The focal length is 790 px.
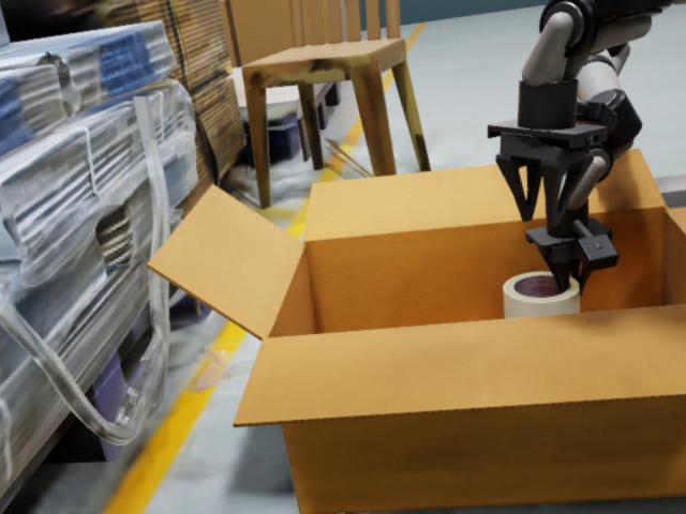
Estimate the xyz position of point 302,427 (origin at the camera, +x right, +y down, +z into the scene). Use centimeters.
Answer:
(-4.9, 20.7, 95.1)

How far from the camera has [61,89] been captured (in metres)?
1.038

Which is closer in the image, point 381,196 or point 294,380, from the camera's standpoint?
point 294,380

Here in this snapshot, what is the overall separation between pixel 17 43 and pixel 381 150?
940 mm

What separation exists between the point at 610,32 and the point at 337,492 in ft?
2.033

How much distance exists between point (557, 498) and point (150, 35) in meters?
1.018

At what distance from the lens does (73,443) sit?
1.174 m

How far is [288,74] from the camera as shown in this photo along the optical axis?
2104 millimetres

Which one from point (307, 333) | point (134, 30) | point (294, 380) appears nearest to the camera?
point (294, 380)

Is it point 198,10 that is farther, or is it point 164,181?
point 198,10

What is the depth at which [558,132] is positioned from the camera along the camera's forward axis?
29.35 inches

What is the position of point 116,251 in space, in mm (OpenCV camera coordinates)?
(-345, -9, 1201)

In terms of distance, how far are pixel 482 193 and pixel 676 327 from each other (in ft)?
1.545

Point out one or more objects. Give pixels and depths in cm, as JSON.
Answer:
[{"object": "translucent plastic wrap strip", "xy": [148, 395], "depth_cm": 115.1}, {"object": "brown wooden furniture", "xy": [278, 67], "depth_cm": 210.6}]

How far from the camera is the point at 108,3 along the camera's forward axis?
160.1 cm

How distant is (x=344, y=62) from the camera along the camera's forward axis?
204.8cm

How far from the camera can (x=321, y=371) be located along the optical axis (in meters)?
0.831

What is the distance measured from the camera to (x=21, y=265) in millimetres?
867
